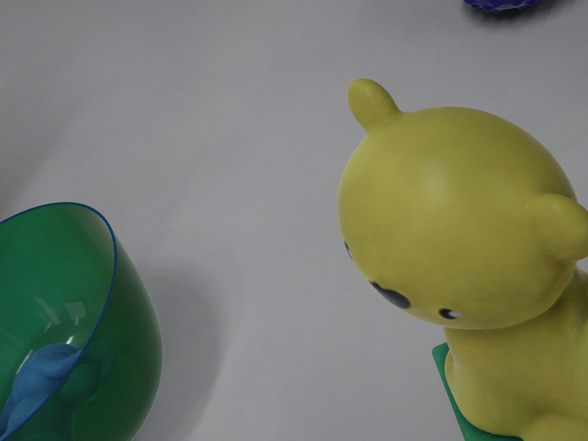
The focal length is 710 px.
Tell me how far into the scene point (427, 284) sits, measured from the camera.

4.9 inches.

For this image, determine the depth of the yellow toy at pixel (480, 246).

4.6 inches.

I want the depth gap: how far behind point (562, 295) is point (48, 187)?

17.0 inches.

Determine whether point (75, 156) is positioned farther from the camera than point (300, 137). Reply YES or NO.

YES.

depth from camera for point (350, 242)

5.3 inches.

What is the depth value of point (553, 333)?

5.3 inches.

